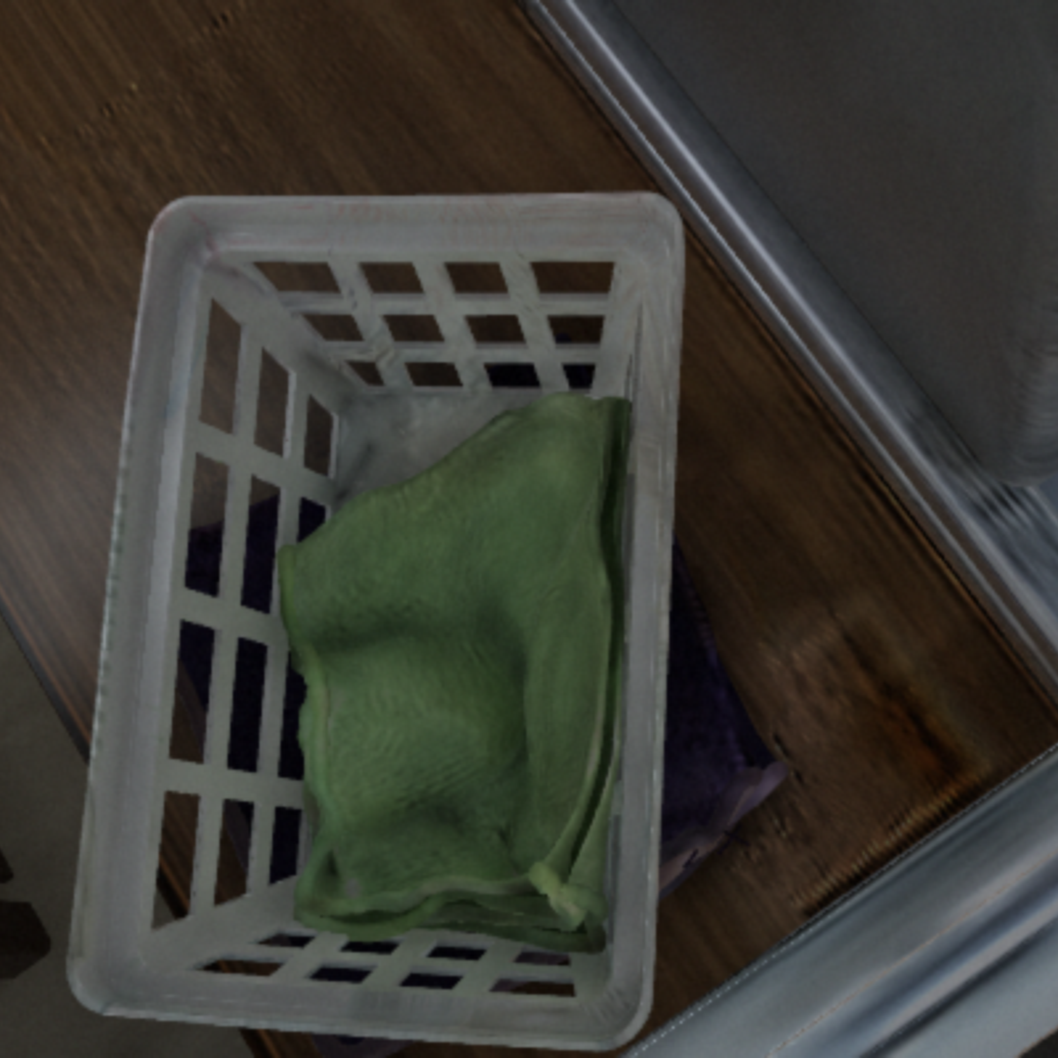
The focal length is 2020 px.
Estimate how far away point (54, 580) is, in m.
0.443
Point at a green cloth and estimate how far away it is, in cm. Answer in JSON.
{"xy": [411, 765], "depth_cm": 38.2}
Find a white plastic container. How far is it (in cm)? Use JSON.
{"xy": [636, 231], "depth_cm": 36.3}
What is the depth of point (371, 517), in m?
0.400
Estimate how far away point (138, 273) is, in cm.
45.5
